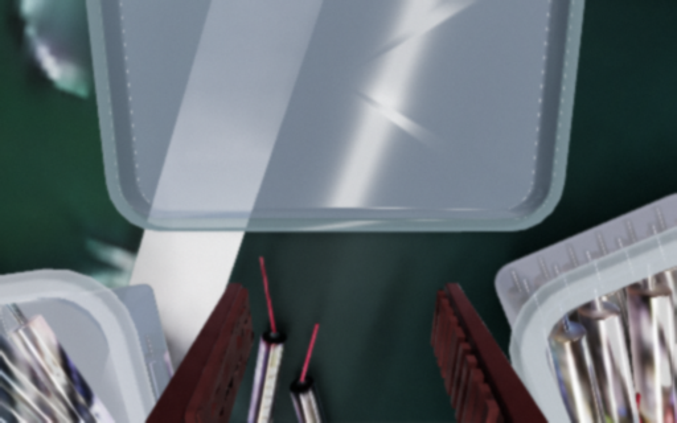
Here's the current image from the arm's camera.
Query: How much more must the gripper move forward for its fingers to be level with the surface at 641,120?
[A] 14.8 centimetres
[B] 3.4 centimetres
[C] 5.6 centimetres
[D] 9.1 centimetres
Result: C
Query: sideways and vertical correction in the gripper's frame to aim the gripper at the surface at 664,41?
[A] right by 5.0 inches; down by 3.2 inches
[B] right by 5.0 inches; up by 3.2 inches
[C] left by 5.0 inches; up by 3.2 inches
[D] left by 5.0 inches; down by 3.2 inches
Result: B
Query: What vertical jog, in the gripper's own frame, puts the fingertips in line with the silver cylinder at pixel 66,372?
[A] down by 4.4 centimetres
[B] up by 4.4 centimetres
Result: A
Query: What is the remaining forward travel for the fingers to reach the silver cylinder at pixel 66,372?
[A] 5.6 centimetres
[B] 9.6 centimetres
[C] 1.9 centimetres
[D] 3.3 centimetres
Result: C
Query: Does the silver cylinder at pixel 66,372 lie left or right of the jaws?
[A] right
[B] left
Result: B
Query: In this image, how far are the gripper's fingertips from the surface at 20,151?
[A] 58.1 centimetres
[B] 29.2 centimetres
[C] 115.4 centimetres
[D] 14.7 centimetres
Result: D
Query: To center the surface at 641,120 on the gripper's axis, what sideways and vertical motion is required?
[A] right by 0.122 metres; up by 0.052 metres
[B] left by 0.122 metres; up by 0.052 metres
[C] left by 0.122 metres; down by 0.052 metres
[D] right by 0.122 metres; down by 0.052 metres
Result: A
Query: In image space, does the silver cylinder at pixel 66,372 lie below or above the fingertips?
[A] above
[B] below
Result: B
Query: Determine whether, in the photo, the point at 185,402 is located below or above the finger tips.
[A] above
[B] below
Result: B
